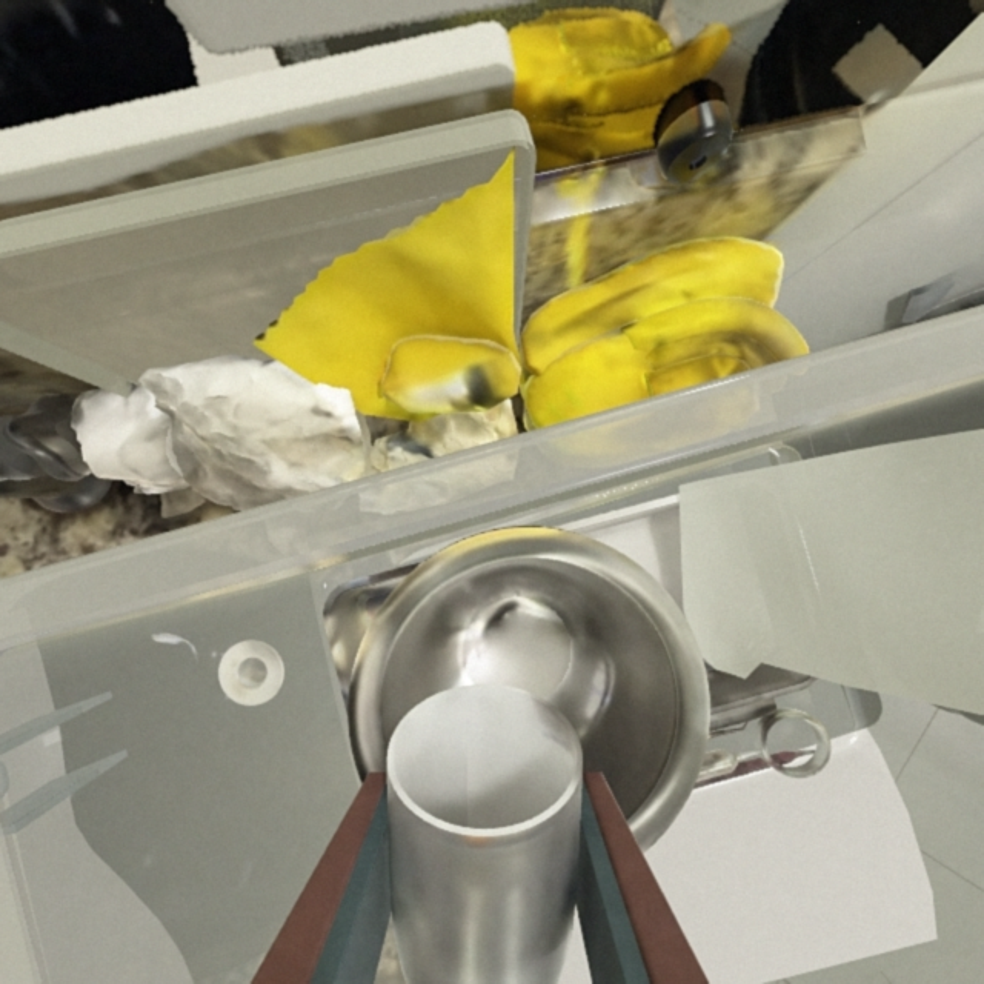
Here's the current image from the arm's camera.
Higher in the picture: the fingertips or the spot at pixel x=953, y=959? The fingertips.
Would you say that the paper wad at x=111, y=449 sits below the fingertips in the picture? No.
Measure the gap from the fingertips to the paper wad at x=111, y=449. Approx. 217 mm.
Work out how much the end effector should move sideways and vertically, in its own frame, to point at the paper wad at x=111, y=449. 172 mm to the left and 92 mm up.
